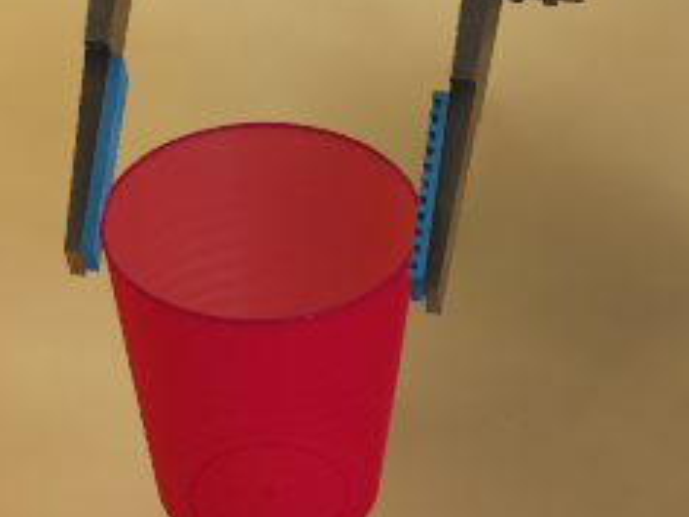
Measured from the camera, the red plastic cup at <270, 454> is 1.62 m away.
The distance from the camera to the spot at <4, 80> comes out to 1.98 m.
The spot at <564, 261> is at a depth of 1.93 m.
The distance from the camera to the spot at <556, 413> is 1.88 m.
By my estimate, the spot at <24, 36> is 1.99 m from the camera.
